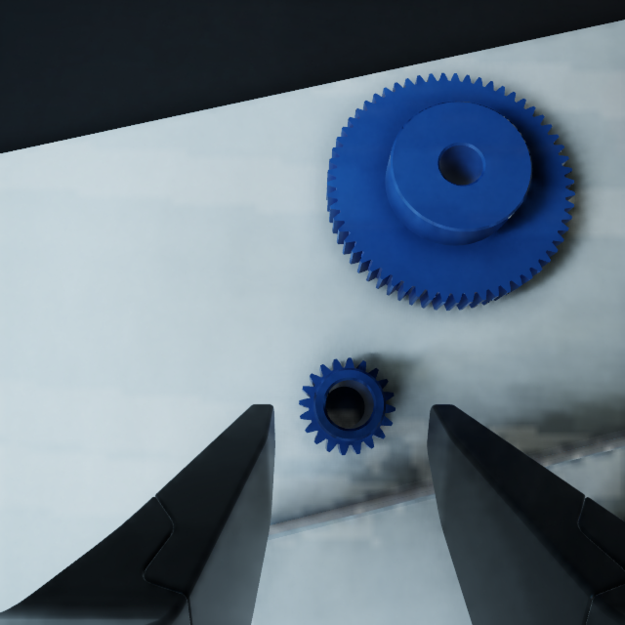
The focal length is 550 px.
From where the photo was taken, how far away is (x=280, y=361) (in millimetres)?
140

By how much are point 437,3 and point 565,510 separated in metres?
0.156

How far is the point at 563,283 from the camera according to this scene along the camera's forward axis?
0.471 feet

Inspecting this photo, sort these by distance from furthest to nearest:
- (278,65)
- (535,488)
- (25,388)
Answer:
(278,65) > (25,388) > (535,488)

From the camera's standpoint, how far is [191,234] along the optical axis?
14.6 cm

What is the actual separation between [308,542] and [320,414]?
0.092ft

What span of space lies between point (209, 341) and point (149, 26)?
0.100m

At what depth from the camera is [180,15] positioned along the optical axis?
0.548ft

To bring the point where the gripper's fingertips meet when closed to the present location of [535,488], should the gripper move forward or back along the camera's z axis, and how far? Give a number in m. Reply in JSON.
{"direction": "back", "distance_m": 0.033}

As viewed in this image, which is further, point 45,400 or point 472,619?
point 45,400

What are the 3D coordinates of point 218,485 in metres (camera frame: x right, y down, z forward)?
(-0.012, 0.023, 0.073)

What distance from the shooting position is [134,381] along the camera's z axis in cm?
13.9

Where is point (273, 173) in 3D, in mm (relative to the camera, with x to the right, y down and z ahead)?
(-11, -38, 150)

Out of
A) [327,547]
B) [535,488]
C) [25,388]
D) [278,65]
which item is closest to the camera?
[535,488]

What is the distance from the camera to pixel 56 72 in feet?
0.536

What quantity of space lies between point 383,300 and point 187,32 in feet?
0.333

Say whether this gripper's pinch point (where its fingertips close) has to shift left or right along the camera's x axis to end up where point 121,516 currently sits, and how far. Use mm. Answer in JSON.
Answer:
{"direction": "left", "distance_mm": 53}

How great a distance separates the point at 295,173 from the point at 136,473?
8.8 centimetres

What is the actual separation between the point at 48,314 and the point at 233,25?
10.1 centimetres

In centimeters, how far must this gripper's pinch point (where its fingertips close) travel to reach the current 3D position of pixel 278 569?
3.7

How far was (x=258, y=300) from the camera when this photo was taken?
0.468 ft

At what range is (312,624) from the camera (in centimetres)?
11.5

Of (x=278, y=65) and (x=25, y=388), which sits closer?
(x=25, y=388)

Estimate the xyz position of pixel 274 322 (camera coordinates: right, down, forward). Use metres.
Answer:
(-0.010, 0.003, 0.142)

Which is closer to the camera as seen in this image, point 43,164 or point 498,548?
point 498,548

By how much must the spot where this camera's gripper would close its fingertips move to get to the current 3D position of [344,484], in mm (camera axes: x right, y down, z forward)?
(0, 20, 28)

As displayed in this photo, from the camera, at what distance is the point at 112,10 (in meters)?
0.167
